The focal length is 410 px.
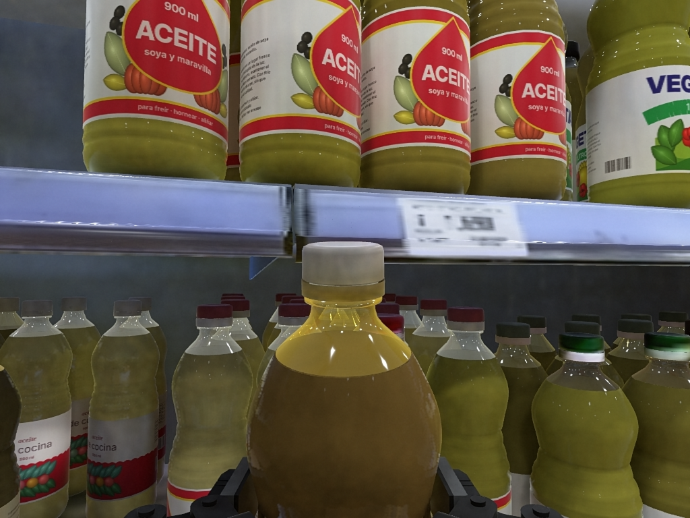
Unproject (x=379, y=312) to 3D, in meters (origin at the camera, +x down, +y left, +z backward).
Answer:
(0.055, -0.035, -0.425)

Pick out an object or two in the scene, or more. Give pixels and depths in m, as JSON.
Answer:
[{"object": "green cap oil bottle", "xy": [581, 403], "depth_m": 0.326}]

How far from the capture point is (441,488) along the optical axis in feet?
0.509

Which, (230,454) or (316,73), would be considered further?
(230,454)

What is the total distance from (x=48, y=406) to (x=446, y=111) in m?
0.545

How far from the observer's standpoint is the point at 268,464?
0.136m

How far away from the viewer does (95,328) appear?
1.963 feet

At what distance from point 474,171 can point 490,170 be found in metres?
0.013

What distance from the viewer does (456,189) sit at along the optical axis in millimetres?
265

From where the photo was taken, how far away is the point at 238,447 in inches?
14.94

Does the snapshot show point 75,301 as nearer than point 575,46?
No

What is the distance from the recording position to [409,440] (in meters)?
0.135

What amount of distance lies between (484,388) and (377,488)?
0.250 m

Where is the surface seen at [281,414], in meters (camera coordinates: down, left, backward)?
(0.052, 0.021, -0.137)

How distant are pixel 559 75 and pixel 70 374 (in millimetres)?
653

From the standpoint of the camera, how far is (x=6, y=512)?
0.305 metres

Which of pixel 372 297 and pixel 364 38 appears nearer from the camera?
pixel 372 297

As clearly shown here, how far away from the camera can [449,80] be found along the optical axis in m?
0.258
